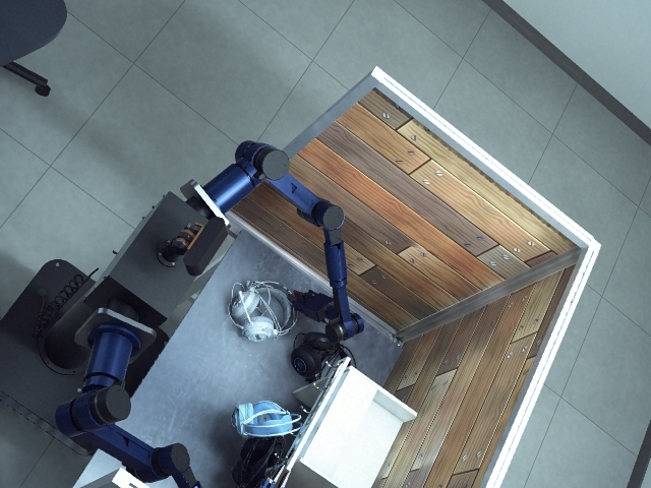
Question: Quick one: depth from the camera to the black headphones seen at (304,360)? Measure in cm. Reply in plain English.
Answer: The distance between the lens and the black headphones seen at (304,360) is 341 cm.

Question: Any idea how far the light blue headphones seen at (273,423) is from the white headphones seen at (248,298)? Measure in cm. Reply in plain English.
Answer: Taking depth into account, the light blue headphones seen at (273,423) and the white headphones seen at (248,298) are 48 cm apart.

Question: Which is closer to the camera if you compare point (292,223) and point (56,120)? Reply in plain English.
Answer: Checking point (292,223) against point (56,120), the one with less depth is point (292,223).

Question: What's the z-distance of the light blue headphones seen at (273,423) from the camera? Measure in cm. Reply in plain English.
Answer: Along the camera's viewing axis, the light blue headphones seen at (273,423) are 304 cm out.

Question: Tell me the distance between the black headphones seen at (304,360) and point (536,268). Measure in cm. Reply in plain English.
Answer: The Euclidean distance from the black headphones seen at (304,360) to point (536,268) measures 81 cm.

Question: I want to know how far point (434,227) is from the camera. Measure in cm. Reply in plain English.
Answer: Point (434,227) lies at roughly 314 cm from the camera.

